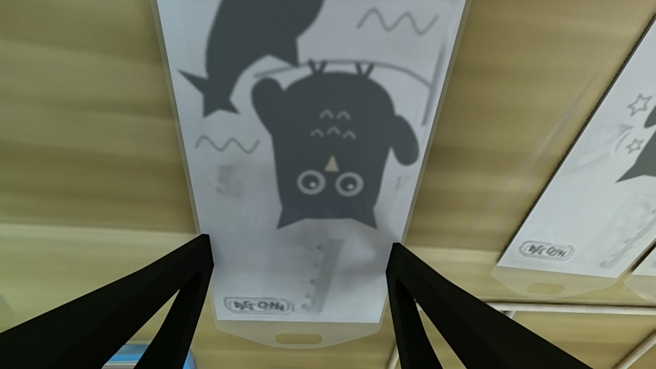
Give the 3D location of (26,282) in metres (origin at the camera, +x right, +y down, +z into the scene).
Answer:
(-0.164, 0.054, 0.153)

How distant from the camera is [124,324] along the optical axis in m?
0.061

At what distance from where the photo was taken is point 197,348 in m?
0.189

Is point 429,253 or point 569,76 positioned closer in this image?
point 569,76

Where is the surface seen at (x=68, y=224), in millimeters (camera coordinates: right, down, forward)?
(-125, 19, 135)

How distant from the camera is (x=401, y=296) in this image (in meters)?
0.104

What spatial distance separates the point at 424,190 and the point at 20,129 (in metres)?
0.171

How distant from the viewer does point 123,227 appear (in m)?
0.137

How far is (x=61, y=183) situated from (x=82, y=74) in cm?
5.3

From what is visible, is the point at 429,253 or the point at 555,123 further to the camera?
the point at 429,253

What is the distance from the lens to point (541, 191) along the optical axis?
0.449 feet

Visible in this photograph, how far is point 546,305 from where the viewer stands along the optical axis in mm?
178

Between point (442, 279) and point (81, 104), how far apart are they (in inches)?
5.64

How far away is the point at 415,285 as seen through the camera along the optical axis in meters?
0.088

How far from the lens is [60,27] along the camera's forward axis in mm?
95

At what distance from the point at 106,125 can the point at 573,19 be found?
18.0 centimetres

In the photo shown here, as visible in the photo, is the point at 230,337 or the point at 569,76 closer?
the point at 569,76
